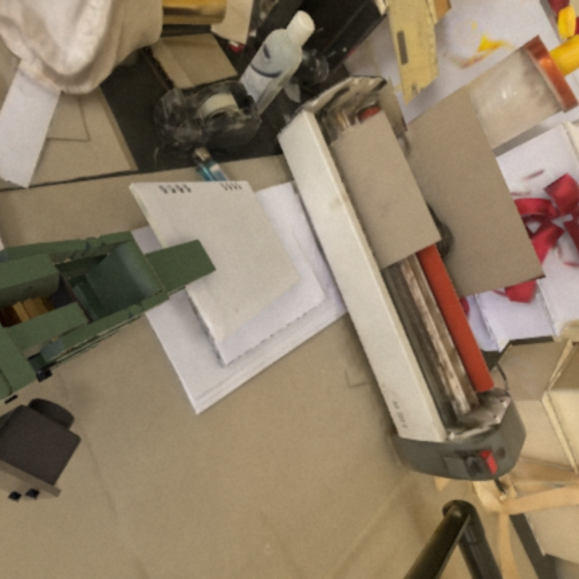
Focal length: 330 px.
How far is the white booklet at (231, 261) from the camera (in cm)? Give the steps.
Physical size ≈ 11.1 cm
Endpoints: (186, 182), (260, 311)
Size in pixels = √((260 − 186)² + (311 − 182)²) = 149 px
Distance from the camera = focal length × physical size / size in pixels = 330 × 11.1 / 149 = 24.6 cm
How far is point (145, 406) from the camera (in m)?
0.240
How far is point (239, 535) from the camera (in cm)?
25.2
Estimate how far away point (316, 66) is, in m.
0.423
